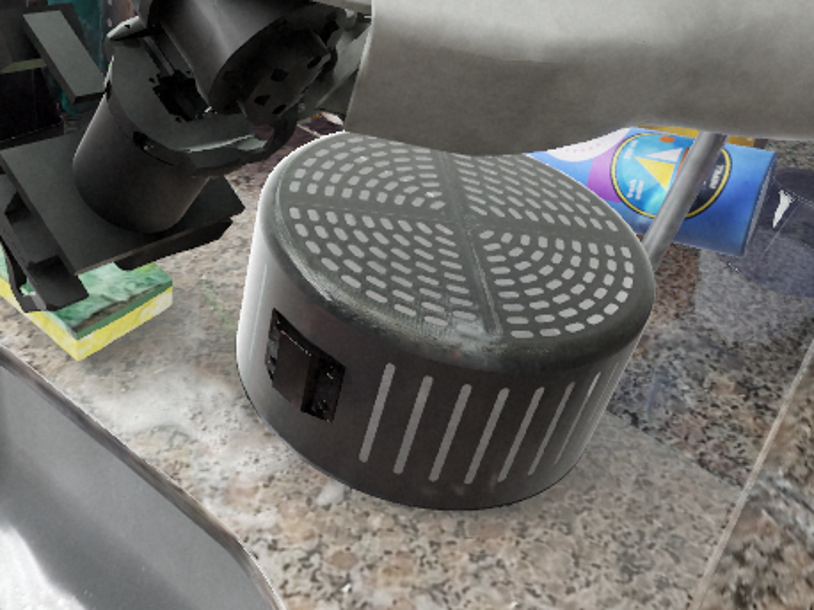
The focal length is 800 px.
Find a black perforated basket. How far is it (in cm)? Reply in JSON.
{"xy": [354, 340], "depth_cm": 34.0}
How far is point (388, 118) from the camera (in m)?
0.317
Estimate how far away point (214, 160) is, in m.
0.326
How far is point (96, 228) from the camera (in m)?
0.364
